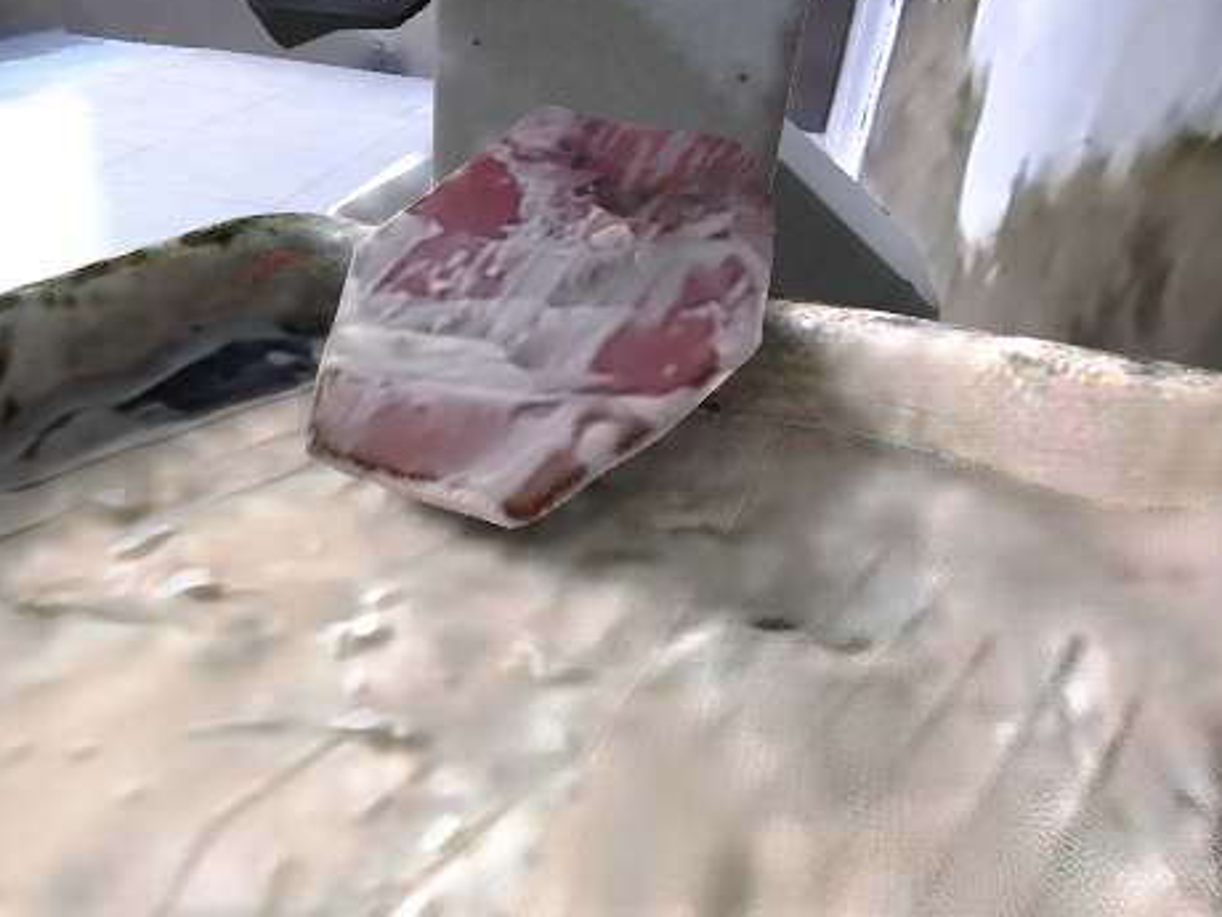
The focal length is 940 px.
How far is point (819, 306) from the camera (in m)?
0.198
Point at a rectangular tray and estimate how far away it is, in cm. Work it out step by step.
Location: (1002, 378)
Edges: (1050, 489), (1076, 345)
Apparent size = sqrt((1076 - 1050)^2 + (489 - 345)^2) = 146 px
Actual size: about 2.9 cm
Depth = focal length * actual size / apparent size = 940 * 2.9 / 146 = 18.7 cm
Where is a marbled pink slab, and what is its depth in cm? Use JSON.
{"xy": [551, 283], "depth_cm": 21.3}
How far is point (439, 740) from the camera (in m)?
0.138
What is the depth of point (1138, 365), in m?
0.173
